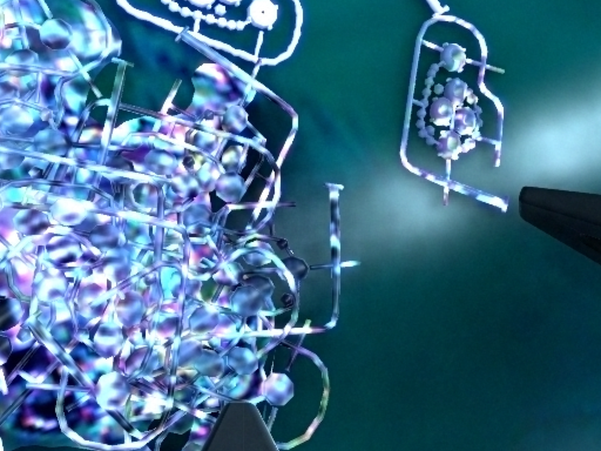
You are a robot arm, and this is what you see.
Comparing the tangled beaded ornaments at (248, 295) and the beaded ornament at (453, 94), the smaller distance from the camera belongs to the tangled beaded ornaments.
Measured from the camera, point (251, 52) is 8 inches away.
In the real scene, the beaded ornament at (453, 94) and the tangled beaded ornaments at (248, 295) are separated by 4 inches, point to point.
